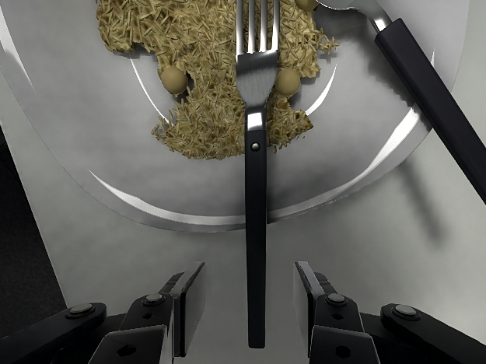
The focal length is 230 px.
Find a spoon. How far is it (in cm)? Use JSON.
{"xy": [473, 160], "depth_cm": 10.3}
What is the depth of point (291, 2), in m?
0.126
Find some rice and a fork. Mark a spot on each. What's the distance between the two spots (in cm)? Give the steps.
Rice: pixel (186, 126), depth ≈ 14.1 cm
Fork: pixel (255, 88), depth ≈ 12.1 cm
Gap across the image ≈ 4.5 cm
Depth gap = 14.1 − 12.1 = 2.0 cm
Distance = √(gap across the image² + depth gap²) = √(4.5² + 2.0²) = 4.9 cm
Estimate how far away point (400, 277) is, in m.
0.178
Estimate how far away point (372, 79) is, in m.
0.127
